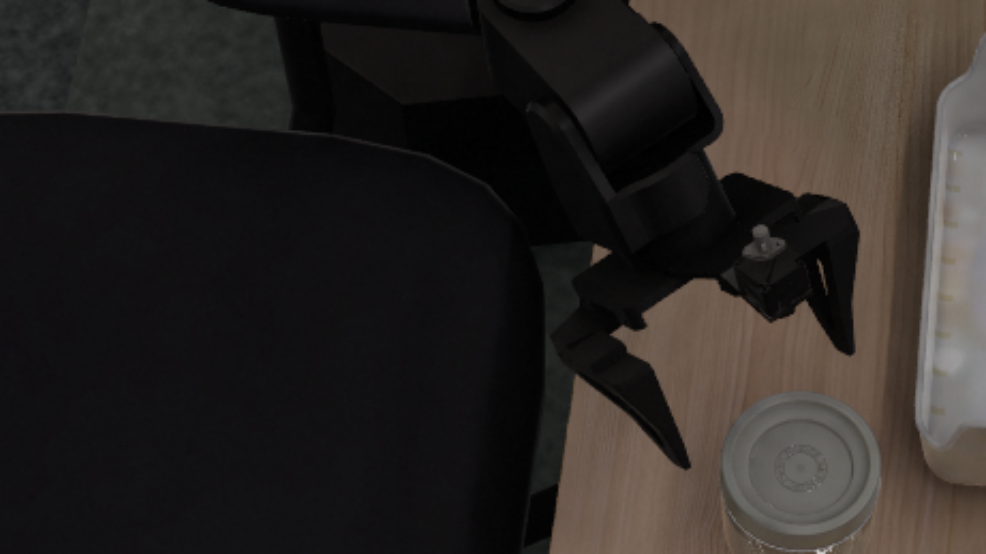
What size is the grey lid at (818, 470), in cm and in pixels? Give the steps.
Actual size ≈ 7.8 cm
Endpoints: (721, 470), (880, 470)
Apparent size = 880 − 721 = 159 px
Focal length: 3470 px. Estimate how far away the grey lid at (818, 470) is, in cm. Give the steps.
Distance from the camera = focal length × actual size / apparent size = 3470 × 7.8 / 159 = 170.2 cm
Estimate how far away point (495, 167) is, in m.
2.399
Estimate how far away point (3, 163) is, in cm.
209.4
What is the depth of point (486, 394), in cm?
200.9
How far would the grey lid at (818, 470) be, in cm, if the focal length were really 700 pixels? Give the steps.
Distance from the camera = focal length × actual size / apparent size = 700 × 7.8 / 159 = 34.3 cm
